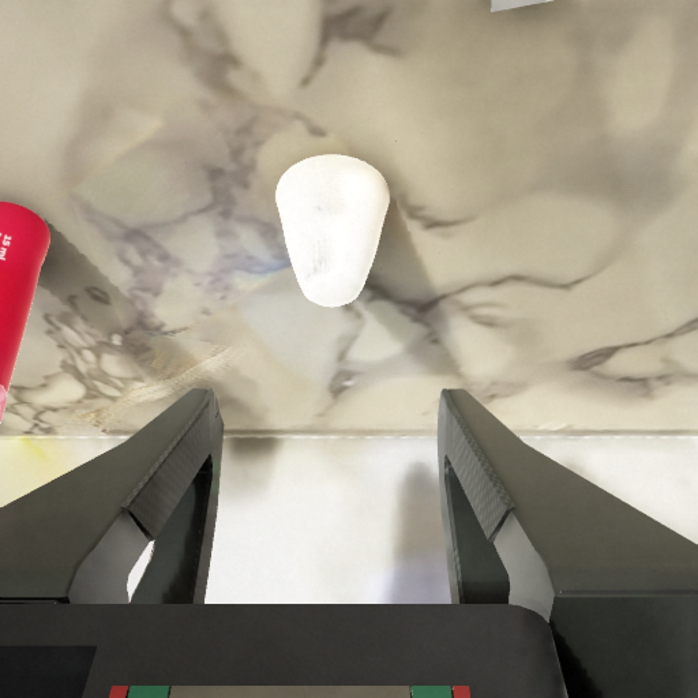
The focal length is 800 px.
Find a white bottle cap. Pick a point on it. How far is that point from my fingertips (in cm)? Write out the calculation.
Where the fingertips would meet: at (329, 414), depth ≈ 16.3 cm
White bottle cap: at (342, 244), depth ≈ 16.8 cm
Forward = object depth − fingertip depth = 16.8 − 16.3 = 0.5 cm
Right of the fingertips ≈ 0.3 cm
Down from the fingertips ≈ -3.5 cm
Straight-line distance = √(forward² + right² + down²) = √(0.5² + 0.3² + (-3.5)²) = 3.5 cm
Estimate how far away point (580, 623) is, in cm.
8.6
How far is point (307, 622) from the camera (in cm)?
8.1
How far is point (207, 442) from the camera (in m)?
0.146
